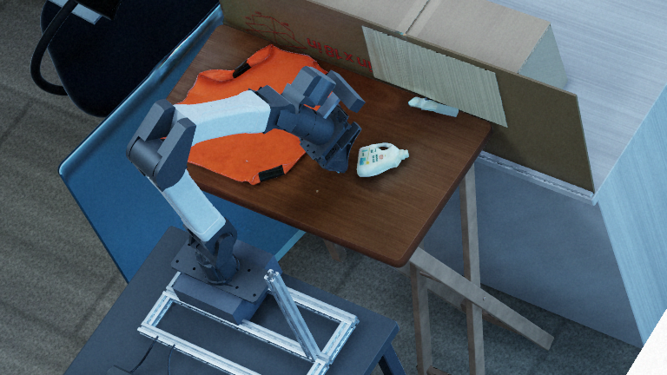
<question>length the white detergent bottle please</question>
<answer>0.10 metres.</answer>
